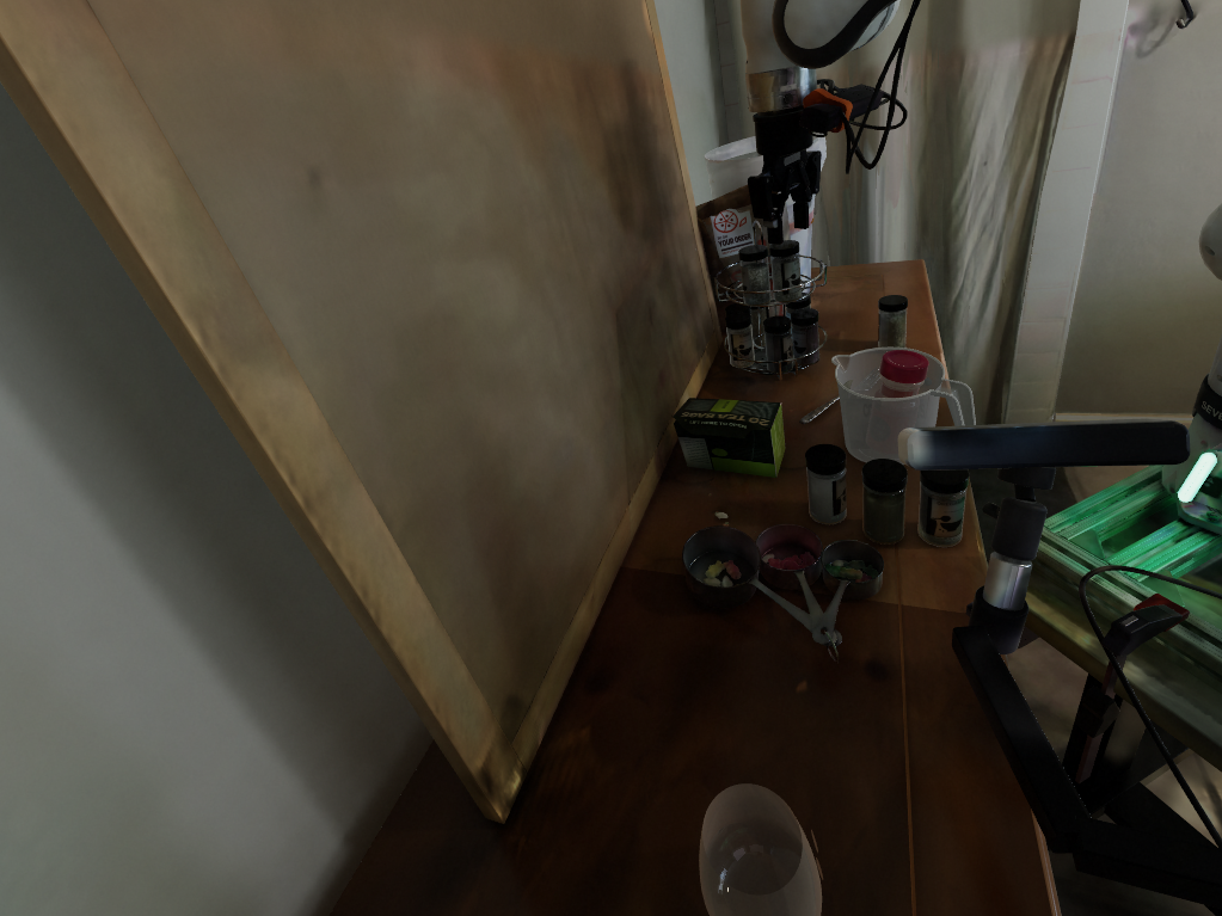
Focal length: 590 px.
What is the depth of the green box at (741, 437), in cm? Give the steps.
Real size ≈ 15.0 cm
Edges: (677, 434), (784, 440)
Size in pixels = √((784 - 677)² + (440 - 434)²) = 107 px
Distance from the camera = focal length · real size / size in pixels = 590 · 15.0 / 107 = 82.7 cm
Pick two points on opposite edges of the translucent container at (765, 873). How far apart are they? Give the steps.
Real size ≈ 8.0 cm
Edges: (700, 873), (821, 873)
Size in pixels = 821 - 700 = 121 px
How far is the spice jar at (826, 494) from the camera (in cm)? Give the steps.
Real size ≈ 9.8 cm
Edges: (826, 444), (826, 524)
Size in pixels = 524 - 444 = 80 px
Distance from the camera = focal length · real size / size in pixels = 590 · 9.8 / 80 = 72.3 cm
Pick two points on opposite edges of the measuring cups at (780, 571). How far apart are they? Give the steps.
Real size ≈ 16.6 cm
Edges: (694, 533), (840, 598)
Size in pixels = √((840 - 694)² + (598 - 533)²) = 160 px
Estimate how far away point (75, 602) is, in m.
0.348
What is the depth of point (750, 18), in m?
0.717
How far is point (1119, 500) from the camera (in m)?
0.735
